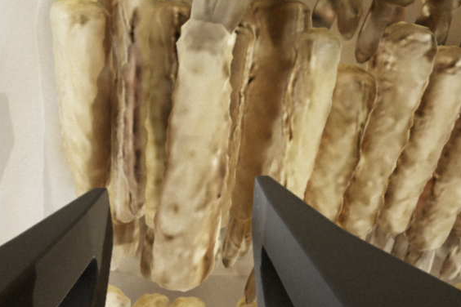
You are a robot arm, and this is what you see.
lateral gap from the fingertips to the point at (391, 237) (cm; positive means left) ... -7.8
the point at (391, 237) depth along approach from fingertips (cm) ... 6.0
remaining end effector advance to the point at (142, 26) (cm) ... 5.6
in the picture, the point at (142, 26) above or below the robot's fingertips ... above
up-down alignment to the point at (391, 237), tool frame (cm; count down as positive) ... 6.1
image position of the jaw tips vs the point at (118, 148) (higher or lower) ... lower
